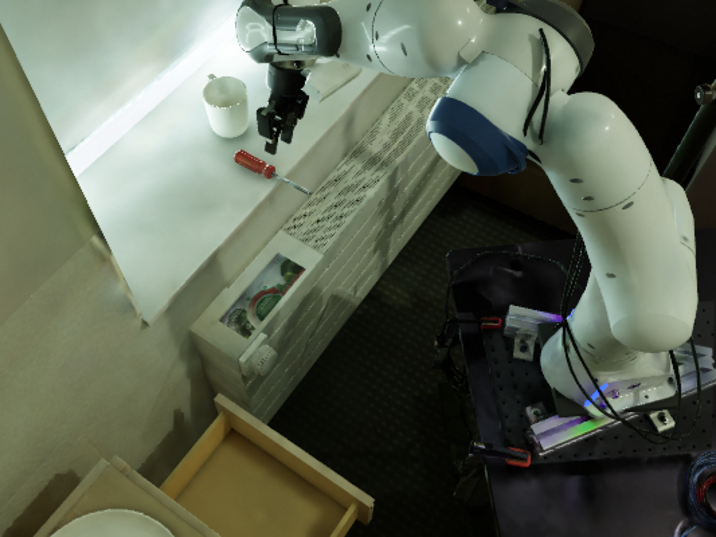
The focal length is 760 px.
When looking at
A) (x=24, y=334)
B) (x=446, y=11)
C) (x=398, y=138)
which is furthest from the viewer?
(x=398, y=138)

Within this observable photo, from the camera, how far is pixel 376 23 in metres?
0.903

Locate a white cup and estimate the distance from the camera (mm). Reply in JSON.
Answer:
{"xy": [223, 90], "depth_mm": 1574}

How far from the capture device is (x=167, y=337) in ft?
4.865

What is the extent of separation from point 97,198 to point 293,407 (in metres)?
0.867

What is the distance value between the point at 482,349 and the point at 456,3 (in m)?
0.720

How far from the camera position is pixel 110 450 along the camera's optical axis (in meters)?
1.513

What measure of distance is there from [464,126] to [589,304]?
41.8 cm

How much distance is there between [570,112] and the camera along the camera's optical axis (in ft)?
2.700

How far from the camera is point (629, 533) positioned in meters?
1.226

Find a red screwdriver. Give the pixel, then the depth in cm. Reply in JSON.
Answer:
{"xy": [247, 161], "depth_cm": 152.6}

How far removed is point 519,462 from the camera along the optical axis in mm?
1261

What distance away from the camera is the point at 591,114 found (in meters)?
0.812

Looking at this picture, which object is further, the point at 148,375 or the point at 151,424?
the point at 151,424

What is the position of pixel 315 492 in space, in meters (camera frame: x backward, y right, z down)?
(-1.577, -0.089, 0.463)

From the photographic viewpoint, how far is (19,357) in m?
1.107

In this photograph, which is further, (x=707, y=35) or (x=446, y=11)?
(x=707, y=35)

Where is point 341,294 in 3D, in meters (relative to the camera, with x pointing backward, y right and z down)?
(-1.903, -0.040, 0.065)

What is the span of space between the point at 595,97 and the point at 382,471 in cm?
140.0
